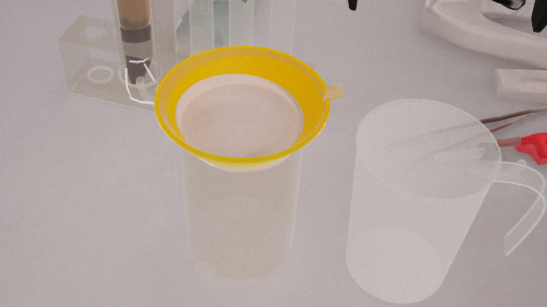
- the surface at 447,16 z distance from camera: 29.0 inches
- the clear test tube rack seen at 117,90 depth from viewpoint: 25.2 inches
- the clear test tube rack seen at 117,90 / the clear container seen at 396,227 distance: 12.5 inches
